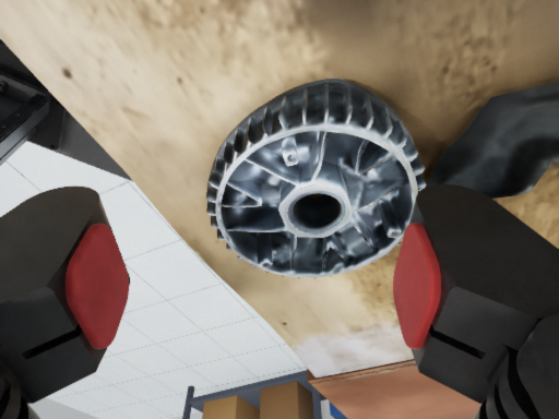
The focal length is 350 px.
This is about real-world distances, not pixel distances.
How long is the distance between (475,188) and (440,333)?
113 millimetres

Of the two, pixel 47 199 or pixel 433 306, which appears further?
pixel 47 199

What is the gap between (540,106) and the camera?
0.15 m

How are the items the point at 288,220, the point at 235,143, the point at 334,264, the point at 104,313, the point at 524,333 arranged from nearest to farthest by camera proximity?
the point at 524,333 < the point at 104,313 < the point at 235,143 < the point at 288,220 < the point at 334,264

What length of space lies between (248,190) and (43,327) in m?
0.10

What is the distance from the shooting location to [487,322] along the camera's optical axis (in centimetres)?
8.2

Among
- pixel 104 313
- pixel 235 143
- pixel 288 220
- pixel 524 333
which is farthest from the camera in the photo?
pixel 288 220

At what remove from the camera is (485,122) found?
0.517 feet

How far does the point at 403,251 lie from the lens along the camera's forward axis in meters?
0.11

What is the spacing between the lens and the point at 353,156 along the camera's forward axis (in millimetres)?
158

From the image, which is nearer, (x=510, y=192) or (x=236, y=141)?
(x=236, y=141)

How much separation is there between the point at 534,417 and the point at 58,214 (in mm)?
130

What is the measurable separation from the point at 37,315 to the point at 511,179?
20.2 cm

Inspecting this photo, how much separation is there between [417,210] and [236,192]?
0.302ft

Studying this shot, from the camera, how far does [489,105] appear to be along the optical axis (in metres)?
0.15

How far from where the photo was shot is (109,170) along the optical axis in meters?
0.81

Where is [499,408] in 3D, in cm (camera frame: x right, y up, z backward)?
(5.0, -4.5, -7.9)

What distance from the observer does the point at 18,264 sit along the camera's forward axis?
0.291ft

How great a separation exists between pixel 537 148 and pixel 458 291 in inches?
4.86

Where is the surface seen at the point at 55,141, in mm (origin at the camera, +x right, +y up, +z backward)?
(-474, 144, -738)

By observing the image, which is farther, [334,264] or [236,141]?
[334,264]

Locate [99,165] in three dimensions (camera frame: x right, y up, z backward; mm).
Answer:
(-410, 101, -797)

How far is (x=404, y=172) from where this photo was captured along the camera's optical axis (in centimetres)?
15.7
